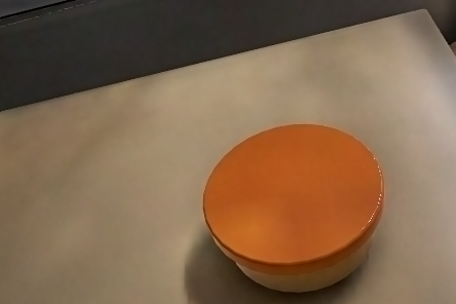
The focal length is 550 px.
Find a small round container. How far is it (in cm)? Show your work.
Location: (332, 196)
Edge pixels: (237, 265), (360, 141)
Size in pixels = √((360 - 237)² + (265 - 141)²) = 175 px
True size ≈ 7.6 cm
Depth = focal length · true size / size in pixels = 550 · 7.6 / 175 = 23.9 cm
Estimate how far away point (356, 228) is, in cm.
20.8
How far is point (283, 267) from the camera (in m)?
0.205
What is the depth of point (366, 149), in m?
0.236
